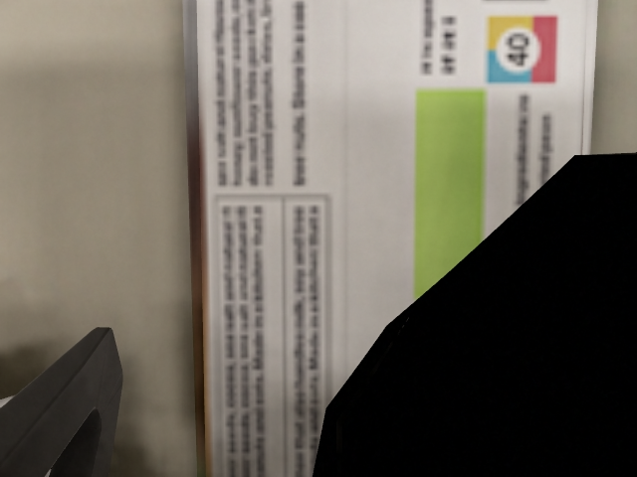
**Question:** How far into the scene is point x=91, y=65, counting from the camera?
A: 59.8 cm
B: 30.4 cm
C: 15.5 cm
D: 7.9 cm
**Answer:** C

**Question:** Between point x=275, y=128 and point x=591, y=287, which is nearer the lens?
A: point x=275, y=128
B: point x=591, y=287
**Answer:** B

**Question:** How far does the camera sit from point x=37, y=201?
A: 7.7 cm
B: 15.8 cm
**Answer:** B

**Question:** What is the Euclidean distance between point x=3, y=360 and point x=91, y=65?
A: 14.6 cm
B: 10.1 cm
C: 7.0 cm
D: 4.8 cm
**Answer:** C

